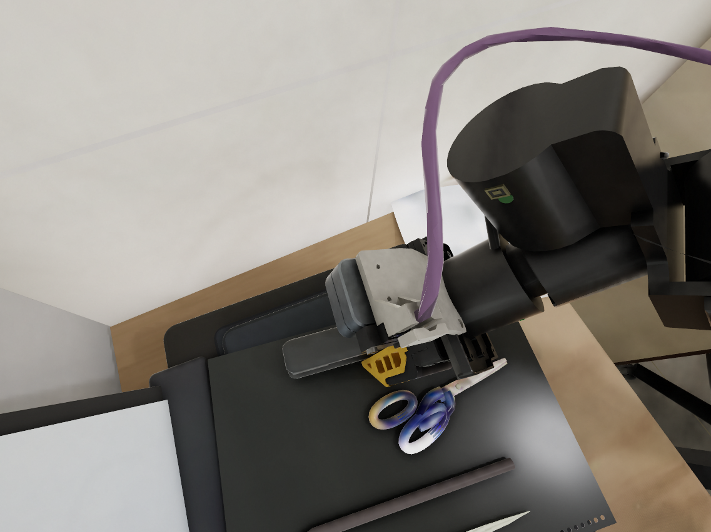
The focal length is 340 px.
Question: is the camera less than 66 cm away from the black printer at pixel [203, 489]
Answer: Yep

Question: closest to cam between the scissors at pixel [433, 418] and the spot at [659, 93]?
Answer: The nearer one is the scissors at pixel [433, 418].

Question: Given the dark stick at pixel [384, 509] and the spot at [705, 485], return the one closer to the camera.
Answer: The dark stick at pixel [384, 509] sits closer.

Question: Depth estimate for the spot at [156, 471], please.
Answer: It's about 26.7 cm away.

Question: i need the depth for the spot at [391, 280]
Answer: Somewhere near 19.3 cm.

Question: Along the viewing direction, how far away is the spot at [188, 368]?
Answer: 31.2 cm, roughly.

